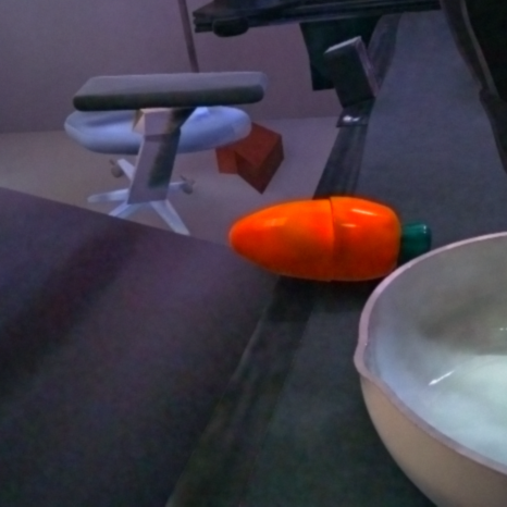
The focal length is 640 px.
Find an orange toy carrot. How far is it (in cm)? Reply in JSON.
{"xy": [358, 229], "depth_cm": 25.9}
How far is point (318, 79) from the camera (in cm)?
115.1
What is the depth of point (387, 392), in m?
0.162
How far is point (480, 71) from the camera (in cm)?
16.0
